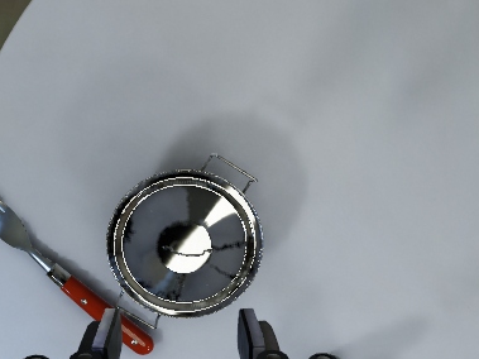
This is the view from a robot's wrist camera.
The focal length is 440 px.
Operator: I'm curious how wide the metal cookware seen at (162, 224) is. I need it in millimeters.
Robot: roughly 99 mm
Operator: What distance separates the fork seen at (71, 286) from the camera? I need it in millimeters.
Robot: It's 313 mm away.
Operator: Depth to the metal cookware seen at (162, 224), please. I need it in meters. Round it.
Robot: It's roughly 0.27 m from the lens.
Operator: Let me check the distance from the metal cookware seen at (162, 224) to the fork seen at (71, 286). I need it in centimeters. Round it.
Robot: 9 cm or so.
